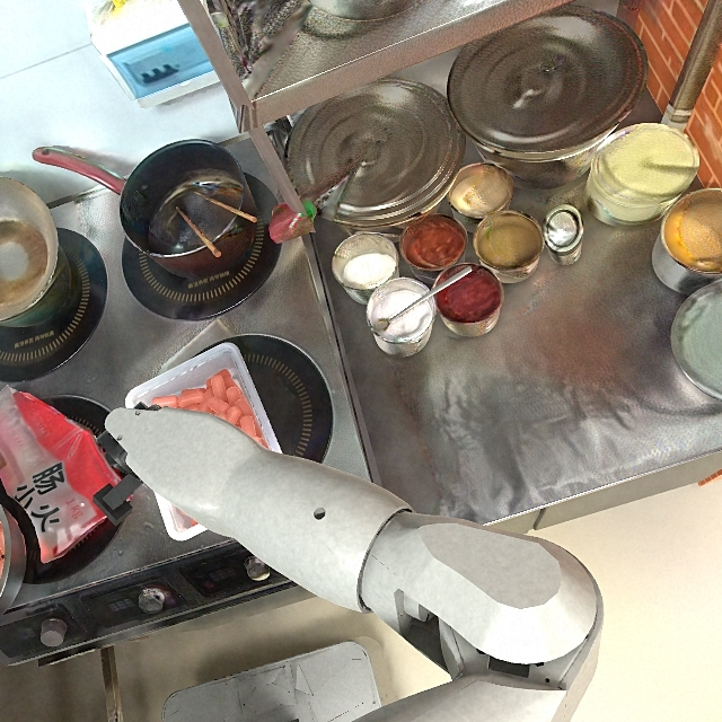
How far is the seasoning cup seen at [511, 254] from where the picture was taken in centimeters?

approximately 118.9 centimetres

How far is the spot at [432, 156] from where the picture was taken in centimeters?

approximately 116.5 centimetres

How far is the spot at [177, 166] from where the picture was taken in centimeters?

approximately 116.8 centimetres

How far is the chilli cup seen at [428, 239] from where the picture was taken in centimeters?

approximately 122.8 centimetres

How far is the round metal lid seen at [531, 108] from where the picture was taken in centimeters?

approximately 114.6 centimetres

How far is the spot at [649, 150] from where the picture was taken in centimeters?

approximately 114.4 centimetres

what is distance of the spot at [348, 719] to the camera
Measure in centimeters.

approximately 149.3 centimetres

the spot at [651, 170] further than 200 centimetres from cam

no

